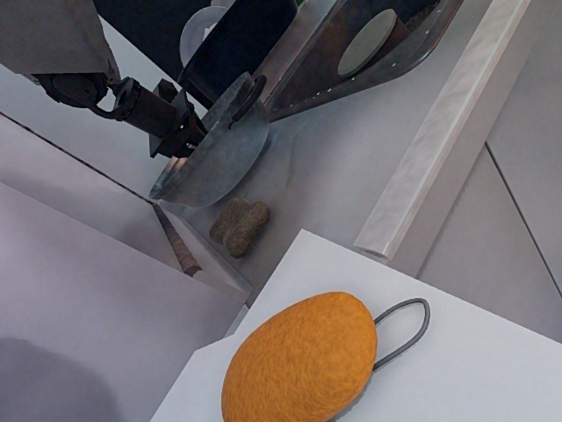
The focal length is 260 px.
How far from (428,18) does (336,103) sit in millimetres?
125

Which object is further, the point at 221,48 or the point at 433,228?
the point at 221,48

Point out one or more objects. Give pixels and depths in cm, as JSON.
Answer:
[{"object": "orange scrubber", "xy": [333, 335], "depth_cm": 10.3}, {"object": "pot", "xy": [194, 185], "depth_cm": 38.4}, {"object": "brown sponge", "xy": [230, 233], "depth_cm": 28.8}]

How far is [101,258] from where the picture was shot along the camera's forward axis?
174mm

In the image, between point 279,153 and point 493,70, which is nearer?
point 493,70

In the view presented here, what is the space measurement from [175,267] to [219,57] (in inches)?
21.60

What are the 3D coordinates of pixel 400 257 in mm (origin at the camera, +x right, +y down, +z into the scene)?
(73, 28, 159)

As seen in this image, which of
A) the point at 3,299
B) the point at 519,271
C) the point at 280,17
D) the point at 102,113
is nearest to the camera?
the point at 3,299

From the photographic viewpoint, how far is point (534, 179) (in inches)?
10.73

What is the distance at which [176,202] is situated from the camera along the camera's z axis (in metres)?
0.43

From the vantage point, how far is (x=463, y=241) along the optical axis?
221 mm

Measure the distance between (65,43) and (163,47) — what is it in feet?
1.98

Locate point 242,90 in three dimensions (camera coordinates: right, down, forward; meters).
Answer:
(-0.054, -0.172, 0.373)

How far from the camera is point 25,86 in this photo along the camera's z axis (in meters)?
0.48

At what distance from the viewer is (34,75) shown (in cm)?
30.1

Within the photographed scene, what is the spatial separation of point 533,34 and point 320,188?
19.8 centimetres

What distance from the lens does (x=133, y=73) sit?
0.56 m

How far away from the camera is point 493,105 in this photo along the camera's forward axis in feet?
0.61
